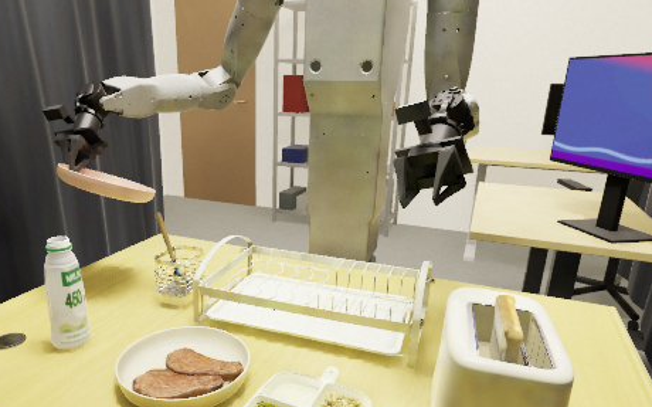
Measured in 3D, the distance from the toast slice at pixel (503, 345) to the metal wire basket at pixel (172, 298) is 0.66 meters.
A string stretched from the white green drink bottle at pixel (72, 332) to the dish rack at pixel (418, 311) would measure 0.60 meters.
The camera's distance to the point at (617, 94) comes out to 1.59 meters.
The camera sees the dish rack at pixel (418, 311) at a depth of 0.79 meters.
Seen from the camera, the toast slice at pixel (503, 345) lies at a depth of 0.57 meters.
